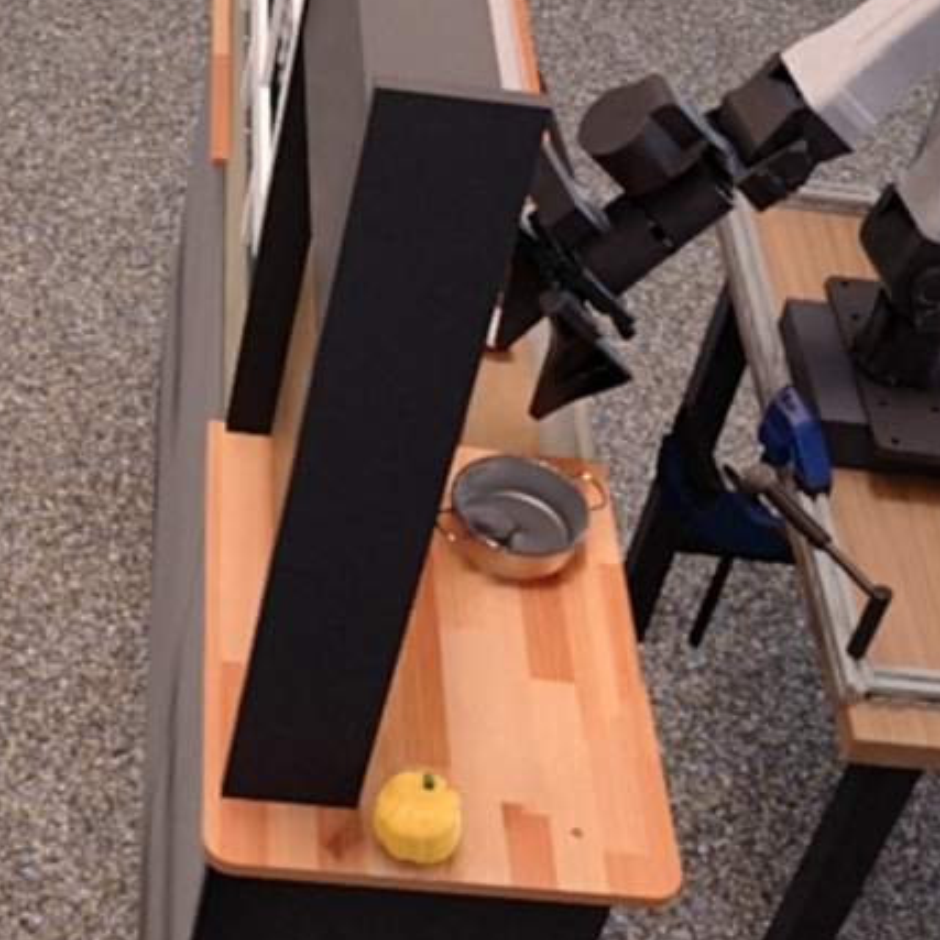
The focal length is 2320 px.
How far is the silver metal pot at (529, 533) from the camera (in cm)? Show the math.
Real size ≈ 9.9 cm
Edges: (449, 493), (582, 538)
Size in the image = √((582 - 449)² + (538 - 493)²) = 140 px
Distance from the camera = focal length · real size / size in the image = 2320 · 9.9 / 140 = 164.1 cm
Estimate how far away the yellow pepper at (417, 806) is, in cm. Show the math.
Real size ≈ 5.2 cm
Edges: (417, 773), (417, 862)
Size in the image = 862 - 773 = 89 px
Distance from the camera = focal length · real size / size in the image = 2320 · 5.2 / 89 = 135.6 cm
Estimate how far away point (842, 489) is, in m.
1.710
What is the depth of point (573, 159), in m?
2.931
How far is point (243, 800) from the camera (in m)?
1.406
